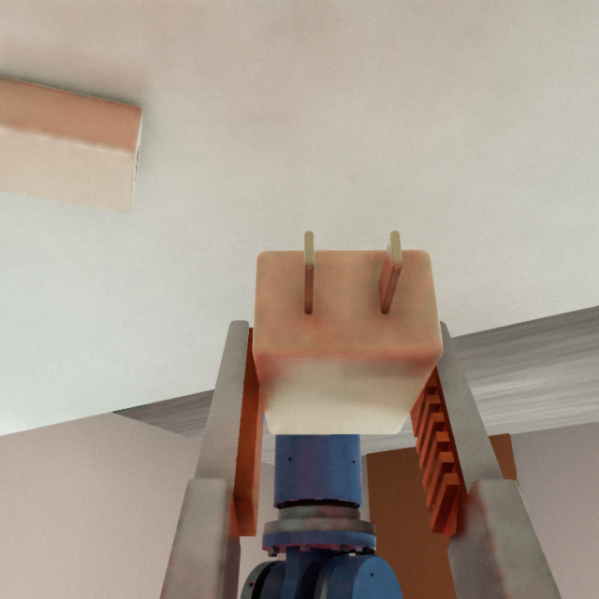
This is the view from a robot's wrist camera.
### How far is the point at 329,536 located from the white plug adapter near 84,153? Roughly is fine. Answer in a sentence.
The distance is about 49cm.

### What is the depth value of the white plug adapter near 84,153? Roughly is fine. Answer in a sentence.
The white plug adapter near 84,153 sits about 18cm away.

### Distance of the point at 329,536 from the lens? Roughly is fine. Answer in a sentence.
The point at 329,536 sits about 57cm away.

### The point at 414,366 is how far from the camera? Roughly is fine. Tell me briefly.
9cm.

